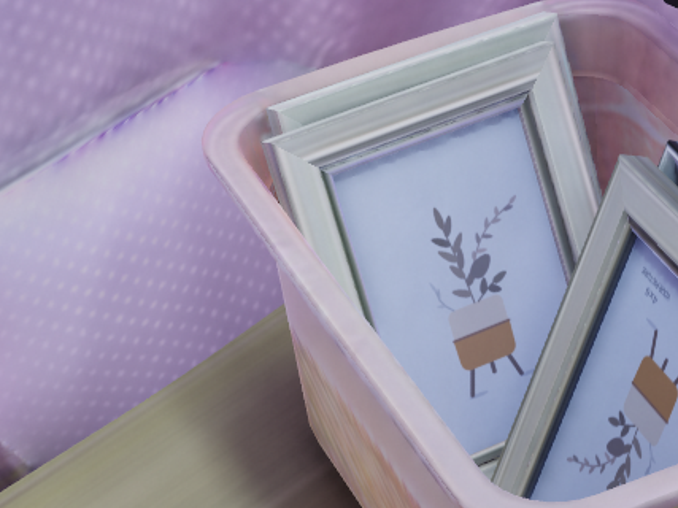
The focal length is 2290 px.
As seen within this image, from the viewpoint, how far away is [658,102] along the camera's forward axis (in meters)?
1.048

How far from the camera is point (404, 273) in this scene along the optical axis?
40.50 inches

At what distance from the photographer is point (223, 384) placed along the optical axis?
3.778ft

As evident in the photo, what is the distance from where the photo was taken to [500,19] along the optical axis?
1.071 metres

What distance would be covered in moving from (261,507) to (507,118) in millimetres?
216

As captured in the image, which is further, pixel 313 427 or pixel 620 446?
pixel 313 427

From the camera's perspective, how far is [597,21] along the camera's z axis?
3.515 feet

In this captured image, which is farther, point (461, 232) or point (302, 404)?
point (302, 404)

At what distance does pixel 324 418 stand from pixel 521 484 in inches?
4.10

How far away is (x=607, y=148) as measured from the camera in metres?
1.099

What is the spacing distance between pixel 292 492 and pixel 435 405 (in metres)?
0.089

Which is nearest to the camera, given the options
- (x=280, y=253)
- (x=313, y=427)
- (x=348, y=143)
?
(x=280, y=253)

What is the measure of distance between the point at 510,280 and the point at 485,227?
28mm

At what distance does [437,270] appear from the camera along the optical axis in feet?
3.394

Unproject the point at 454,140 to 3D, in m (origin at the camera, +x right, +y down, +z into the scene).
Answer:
(0.052, -0.051, 1.032)

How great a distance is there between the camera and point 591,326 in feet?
3.194

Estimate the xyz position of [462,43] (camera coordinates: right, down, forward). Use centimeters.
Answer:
(5.6, -9.6, 104.3)

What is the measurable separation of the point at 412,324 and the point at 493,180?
7.6cm

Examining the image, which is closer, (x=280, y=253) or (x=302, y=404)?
(x=280, y=253)

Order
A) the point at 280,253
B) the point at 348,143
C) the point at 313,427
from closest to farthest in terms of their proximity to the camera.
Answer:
the point at 280,253
the point at 348,143
the point at 313,427

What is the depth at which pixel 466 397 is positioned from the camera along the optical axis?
1046 mm

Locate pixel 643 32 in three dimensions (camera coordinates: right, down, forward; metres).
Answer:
(0.140, -0.102, 1.053)

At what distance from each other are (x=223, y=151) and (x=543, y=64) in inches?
6.02
